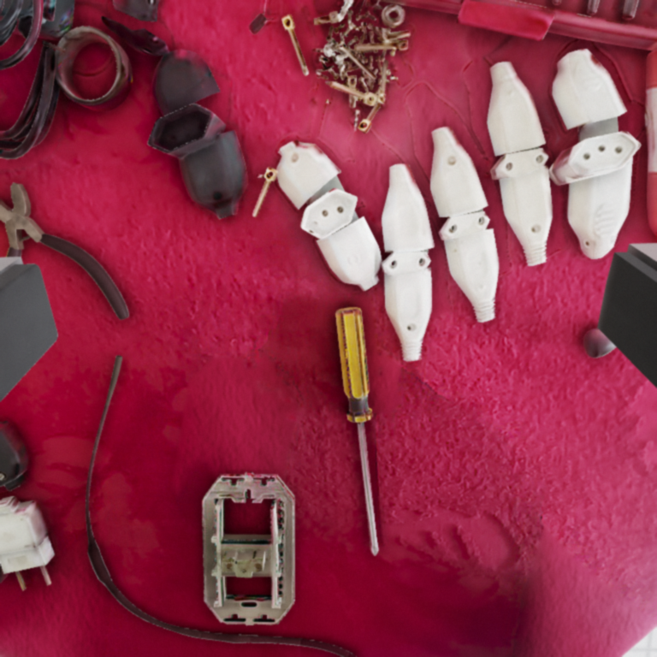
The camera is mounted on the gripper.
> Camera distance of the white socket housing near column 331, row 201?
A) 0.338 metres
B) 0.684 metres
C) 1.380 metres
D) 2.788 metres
A)
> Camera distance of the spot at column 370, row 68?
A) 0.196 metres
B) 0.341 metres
B)
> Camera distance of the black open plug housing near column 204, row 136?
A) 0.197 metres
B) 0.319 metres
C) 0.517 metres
B)
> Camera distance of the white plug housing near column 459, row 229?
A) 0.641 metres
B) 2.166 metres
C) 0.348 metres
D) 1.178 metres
C)
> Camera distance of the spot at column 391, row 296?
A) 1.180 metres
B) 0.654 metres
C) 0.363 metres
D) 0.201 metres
C)
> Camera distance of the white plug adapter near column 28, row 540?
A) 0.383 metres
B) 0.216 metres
A)
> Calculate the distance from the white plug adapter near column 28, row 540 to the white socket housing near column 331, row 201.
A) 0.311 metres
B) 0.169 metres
A)
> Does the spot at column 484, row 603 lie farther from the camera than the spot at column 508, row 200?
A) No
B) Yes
B)
